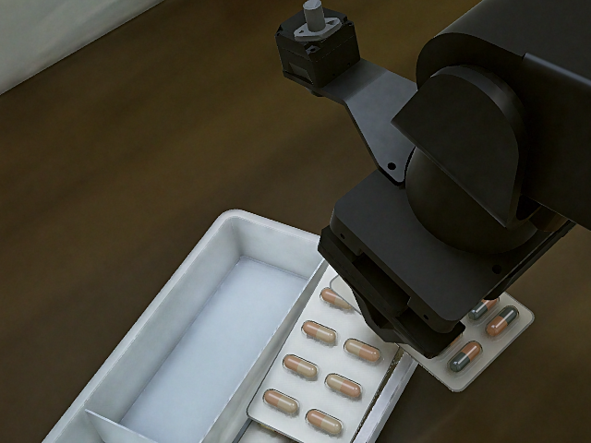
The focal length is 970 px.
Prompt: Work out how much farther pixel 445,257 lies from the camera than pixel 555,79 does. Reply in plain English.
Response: That's about 3.9 inches.

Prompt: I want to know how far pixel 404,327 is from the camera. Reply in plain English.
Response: Maybe 15.2 inches.

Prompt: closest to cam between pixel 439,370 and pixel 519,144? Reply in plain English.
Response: The closer one is pixel 519,144.

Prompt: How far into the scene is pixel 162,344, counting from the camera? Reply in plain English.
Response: It's about 21.3 inches away.

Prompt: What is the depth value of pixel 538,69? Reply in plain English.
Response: Maybe 10.8 inches.

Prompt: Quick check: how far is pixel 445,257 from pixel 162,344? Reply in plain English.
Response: That's roughly 8.7 inches.

